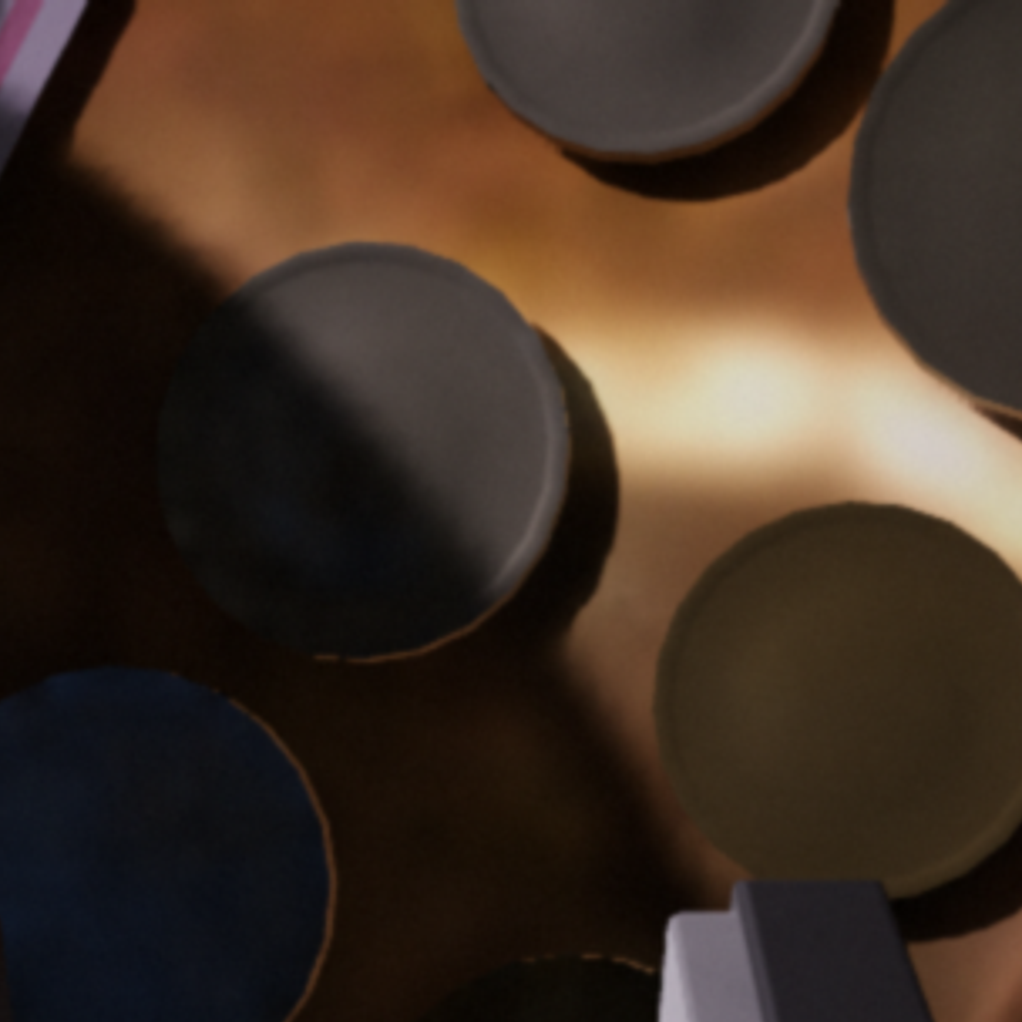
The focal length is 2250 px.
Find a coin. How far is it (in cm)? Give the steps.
Location: (361, 485)
Edges: (289, 648), (436, 256)
Size in the image = √((436 - 289)² + (648 - 256)²) = 419 px
Physical size ≈ 2.5 cm
Distance from the camera = focal length × physical size / size in the image = 2250 × 2.5 / 419 = 13.4 cm
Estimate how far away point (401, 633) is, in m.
0.133
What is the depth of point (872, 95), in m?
0.129
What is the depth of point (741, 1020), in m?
0.094
